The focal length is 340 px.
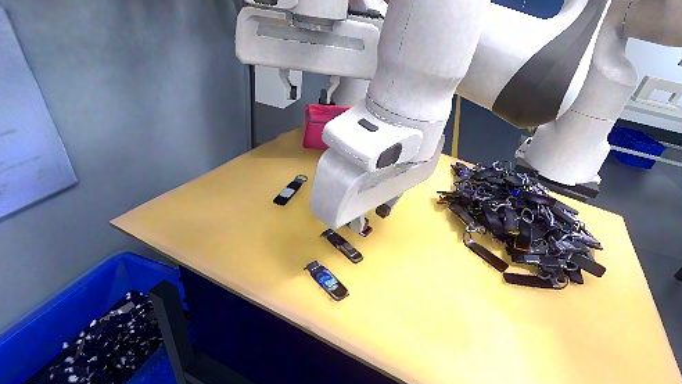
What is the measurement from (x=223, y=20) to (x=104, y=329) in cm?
84.1

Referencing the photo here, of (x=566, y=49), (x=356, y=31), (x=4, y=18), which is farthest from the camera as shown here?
(x=4, y=18)

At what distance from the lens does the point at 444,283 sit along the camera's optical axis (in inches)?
16.44

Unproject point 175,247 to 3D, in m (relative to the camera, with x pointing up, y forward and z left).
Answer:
(-0.067, 0.427, 0.193)

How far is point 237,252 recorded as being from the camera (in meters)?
0.43

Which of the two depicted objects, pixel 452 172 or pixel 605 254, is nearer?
pixel 605 254

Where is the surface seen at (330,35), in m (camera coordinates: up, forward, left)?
(0.213, 0.470, 0.009)

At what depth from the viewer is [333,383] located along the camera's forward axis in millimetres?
518

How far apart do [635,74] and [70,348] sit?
125.6 centimetres

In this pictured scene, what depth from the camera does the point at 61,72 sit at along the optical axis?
0.67m

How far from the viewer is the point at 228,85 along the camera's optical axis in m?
1.10

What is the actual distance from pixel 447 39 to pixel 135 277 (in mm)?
942

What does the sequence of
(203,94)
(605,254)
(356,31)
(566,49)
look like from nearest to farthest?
(566,49) < (356,31) < (605,254) < (203,94)

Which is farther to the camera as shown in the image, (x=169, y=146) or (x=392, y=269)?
(x=169, y=146)

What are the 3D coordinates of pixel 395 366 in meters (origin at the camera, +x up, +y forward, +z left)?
(-0.171, 0.323, -0.057)

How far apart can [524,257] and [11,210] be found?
2.809 feet

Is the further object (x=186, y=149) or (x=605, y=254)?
(x=186, y=149)

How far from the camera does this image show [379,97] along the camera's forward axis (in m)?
0.32

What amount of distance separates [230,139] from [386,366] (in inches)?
40.42

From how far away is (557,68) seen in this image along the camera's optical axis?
279 mm

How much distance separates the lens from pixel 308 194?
547 millimetres

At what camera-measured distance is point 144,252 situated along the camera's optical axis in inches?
38.76

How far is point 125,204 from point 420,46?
849 mm
